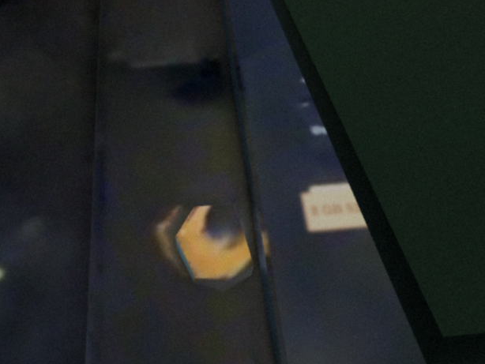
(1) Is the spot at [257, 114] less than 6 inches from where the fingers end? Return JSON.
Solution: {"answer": true}
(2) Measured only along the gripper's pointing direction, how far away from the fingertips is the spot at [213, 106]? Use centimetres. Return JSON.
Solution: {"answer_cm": 12.1}
